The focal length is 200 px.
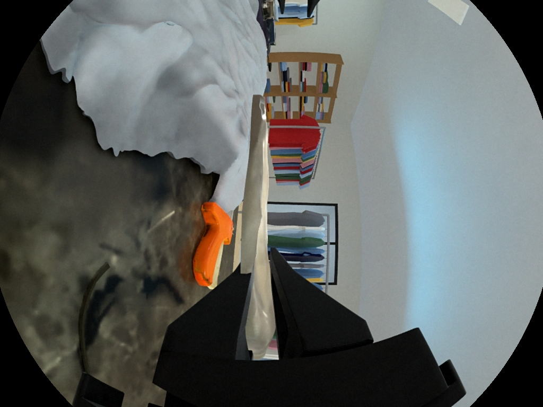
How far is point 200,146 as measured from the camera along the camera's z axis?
228mm

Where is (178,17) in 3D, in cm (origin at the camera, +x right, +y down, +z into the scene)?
(-9.9, -19.7, 12.3)

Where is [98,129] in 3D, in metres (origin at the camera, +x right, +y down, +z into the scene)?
(-0.121, -0.052, 0.092)

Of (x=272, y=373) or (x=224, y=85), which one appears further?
(x=224, y=85)

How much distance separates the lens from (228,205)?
34.8 cm

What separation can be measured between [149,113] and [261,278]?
168 millimetres

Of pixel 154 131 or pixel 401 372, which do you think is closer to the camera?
pixel 401 372

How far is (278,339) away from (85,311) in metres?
0.13

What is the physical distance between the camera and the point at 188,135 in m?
0.21

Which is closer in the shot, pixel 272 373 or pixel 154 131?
pixel 272 373

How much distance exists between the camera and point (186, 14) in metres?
0.13

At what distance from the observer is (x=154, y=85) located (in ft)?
0.44

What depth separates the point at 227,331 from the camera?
40 mm

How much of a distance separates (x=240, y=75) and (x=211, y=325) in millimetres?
380

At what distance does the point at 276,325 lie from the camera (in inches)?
3.39

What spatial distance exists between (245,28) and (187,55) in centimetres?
26.9

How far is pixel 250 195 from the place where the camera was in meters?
0.08

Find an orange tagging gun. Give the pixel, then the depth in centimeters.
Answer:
(216, 239), 28.3 centimeters
